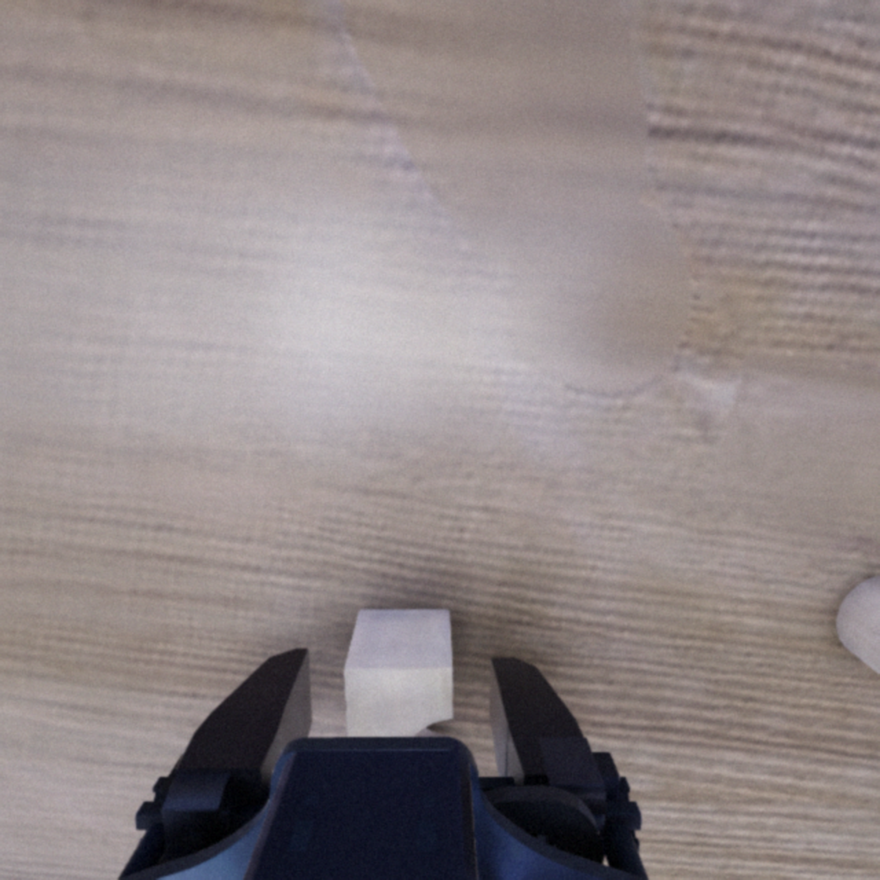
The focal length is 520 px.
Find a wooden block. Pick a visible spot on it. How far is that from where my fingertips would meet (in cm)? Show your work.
Where the fingertips would meet: pixel (402, 685), depth ~ 15.1 cm
Wooden block: pixel (387, 664), depth ~ 13.8 cm
Forward = object depth - fingertip depth = 13.8 - 15.1 = -1.3 cm
Right of the fingertips ~ -0.3 cm
Down from the fingertips ~ -1.2 cm
Total distance = sqrt(forward**2 + right**2 + down**2) = sqrt((-1.3)**2 + (-0.3)**2 + (-1.2)**2) = 1.8 cm
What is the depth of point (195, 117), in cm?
13.6
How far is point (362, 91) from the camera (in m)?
0.14
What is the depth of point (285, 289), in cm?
14.5
